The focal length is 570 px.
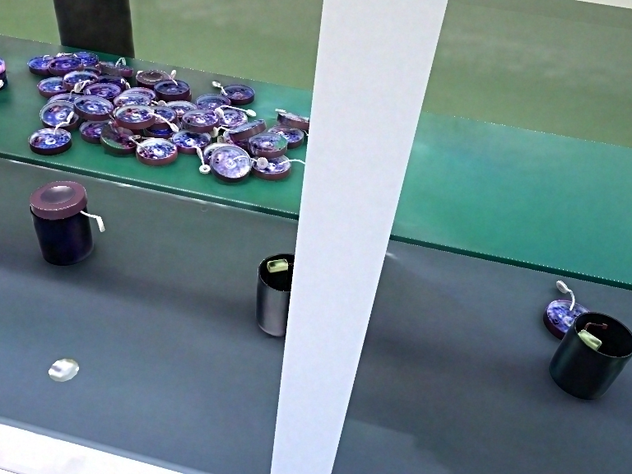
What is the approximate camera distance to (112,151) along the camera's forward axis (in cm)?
85.3

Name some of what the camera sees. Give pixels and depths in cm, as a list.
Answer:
- black cylindrical container [601, 357]: 57.3 cm

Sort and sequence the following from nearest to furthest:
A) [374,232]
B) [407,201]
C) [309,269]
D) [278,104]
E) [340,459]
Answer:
[374,232], [309,269], [340,459], [407,201], [278,104]

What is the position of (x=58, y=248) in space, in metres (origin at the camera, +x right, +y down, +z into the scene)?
(-0.302, 0.014, 0.662)

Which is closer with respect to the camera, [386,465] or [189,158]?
[386,465]

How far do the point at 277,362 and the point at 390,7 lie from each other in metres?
0.472

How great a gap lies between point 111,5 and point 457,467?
3.591ft

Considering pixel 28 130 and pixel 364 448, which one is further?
pixel 28 130

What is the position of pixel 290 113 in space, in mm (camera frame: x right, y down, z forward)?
(-45, -213, 986)

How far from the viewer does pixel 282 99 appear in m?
1.056

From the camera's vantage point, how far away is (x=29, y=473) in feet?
1.569

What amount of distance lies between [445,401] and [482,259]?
245 millimetres

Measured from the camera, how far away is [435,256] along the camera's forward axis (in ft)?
2.529

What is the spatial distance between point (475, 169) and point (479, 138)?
4.17 inches

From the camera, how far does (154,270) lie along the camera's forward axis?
69.3 cm

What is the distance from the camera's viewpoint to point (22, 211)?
75.0cm

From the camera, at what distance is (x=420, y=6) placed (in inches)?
7.38

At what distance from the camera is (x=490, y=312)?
701 millimetres
